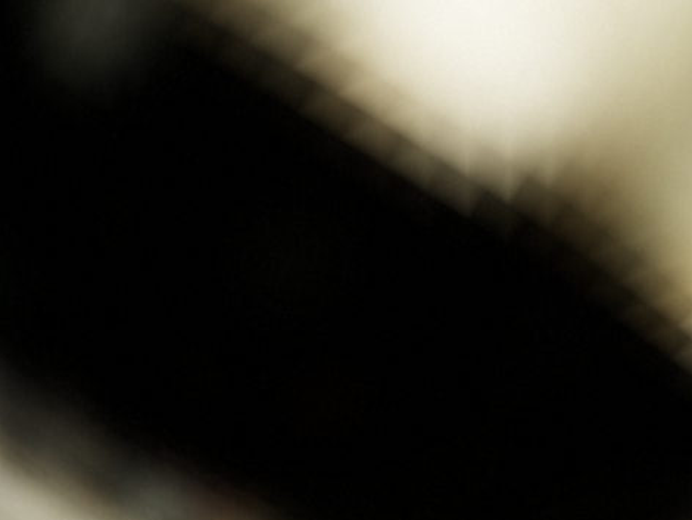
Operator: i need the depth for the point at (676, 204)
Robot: 16.1 inches.
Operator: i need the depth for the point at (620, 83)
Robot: 14.9 inches.
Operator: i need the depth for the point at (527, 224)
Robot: 17.1 inches.
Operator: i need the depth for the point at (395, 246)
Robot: 18.0 inches.
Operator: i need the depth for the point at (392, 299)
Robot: 18.8 inches.
